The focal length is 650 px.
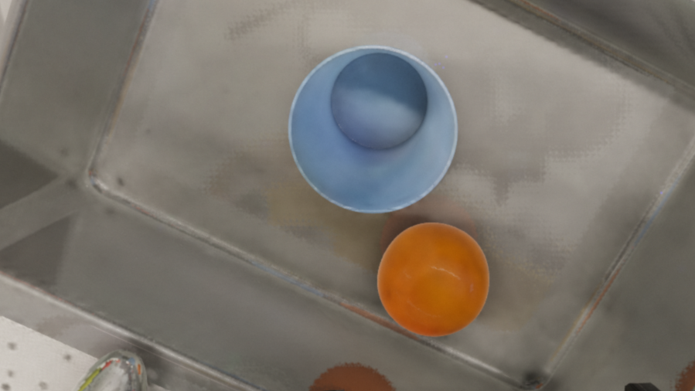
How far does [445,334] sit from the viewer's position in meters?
0.24

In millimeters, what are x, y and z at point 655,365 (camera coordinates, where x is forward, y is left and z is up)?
(217, -104, -57)

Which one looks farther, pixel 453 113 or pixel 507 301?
pixel 507 301

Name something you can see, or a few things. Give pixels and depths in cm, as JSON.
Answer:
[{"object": "blue cup", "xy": [384, 124], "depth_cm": 25.0}, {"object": "orange ball", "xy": [431, 294], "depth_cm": 22.7}]

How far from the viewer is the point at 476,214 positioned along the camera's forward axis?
10.15 inches

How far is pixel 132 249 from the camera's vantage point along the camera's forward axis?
0.24 metres

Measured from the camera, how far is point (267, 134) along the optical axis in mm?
256

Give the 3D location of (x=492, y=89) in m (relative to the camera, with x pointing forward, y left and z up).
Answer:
(0.244, -0.055, 0.040)

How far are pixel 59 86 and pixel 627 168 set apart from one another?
0.675 feet

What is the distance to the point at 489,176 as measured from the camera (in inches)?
9.97

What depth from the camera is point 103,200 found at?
0.865 feet

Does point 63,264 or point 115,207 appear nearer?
point 63,264

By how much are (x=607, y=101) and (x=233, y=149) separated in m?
0.14

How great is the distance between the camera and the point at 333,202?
192 mm

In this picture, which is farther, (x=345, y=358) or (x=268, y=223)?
(x=268, y=223)

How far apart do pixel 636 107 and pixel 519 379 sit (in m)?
0.12

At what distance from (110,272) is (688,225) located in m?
0.20

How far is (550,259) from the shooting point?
0.26 meters
